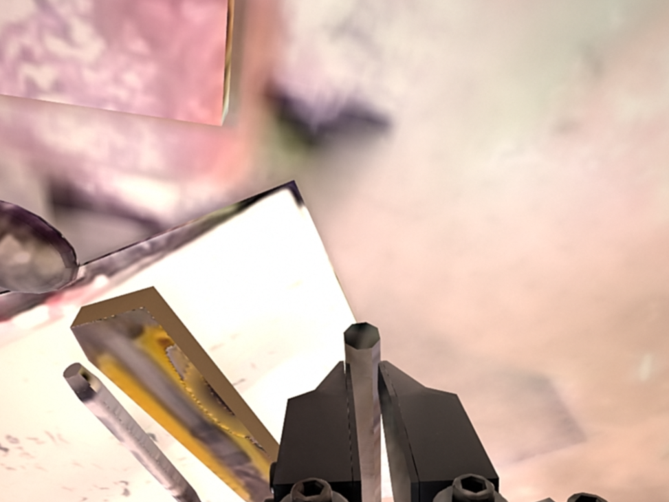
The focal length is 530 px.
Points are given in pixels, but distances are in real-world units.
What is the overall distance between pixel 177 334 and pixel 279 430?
3.18 inches

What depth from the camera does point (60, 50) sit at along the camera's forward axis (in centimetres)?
13.6

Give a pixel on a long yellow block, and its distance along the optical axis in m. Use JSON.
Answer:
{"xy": [233, 445], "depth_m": 0.243}

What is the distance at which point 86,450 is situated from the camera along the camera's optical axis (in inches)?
10.59

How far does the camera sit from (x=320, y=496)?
0.07 metres

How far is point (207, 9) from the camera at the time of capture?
5.06 inches

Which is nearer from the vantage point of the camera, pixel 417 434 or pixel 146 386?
pixel 417 434

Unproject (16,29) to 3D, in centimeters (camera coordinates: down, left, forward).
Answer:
(-5.5, 7.8, 13.3)

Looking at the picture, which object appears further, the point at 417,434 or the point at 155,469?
the point at 155,469

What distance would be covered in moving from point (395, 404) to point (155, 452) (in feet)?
0.66

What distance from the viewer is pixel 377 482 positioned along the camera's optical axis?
162mm

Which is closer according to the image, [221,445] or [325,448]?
[325,448]

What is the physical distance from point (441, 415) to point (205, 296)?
0.416ft

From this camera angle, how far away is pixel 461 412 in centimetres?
9.3

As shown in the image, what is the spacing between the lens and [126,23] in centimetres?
13.1

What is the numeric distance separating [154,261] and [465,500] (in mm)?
151

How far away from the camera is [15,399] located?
24.3cm

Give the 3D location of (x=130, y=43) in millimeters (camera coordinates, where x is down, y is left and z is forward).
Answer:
(-52, 51, 134)
